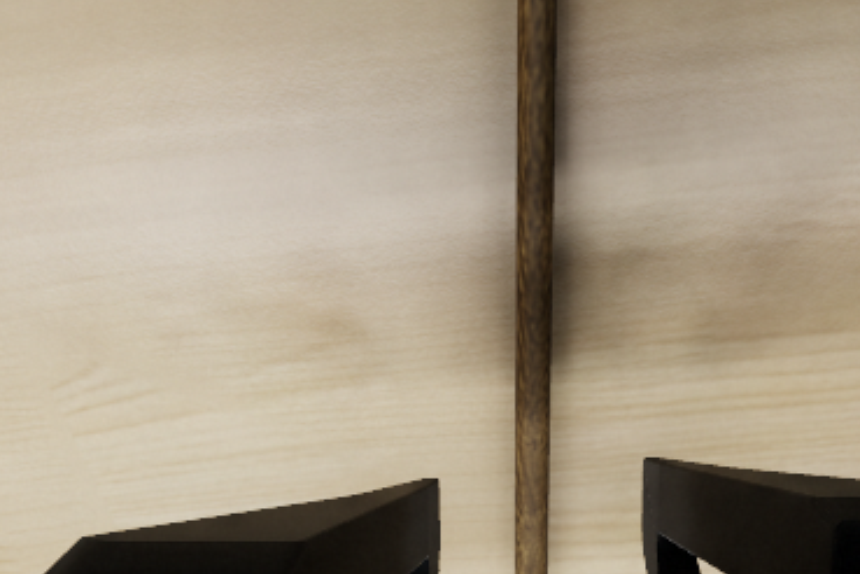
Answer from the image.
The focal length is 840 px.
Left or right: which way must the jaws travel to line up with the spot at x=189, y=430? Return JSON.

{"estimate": "left"}

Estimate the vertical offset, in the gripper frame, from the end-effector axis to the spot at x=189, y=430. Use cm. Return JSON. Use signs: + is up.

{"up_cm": 0.3}

